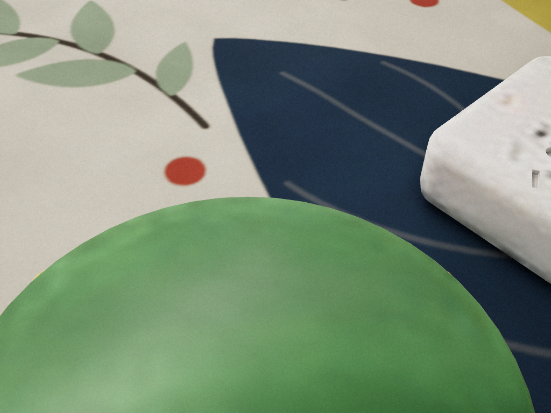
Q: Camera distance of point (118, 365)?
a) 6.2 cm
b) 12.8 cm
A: a
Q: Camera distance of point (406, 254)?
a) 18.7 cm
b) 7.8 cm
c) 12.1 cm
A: b
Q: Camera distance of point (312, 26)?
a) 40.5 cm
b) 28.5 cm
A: b
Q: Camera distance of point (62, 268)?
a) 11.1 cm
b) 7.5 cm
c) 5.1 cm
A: b
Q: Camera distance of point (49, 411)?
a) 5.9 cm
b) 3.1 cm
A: a
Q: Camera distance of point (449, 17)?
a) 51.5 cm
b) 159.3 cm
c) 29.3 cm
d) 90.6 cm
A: c
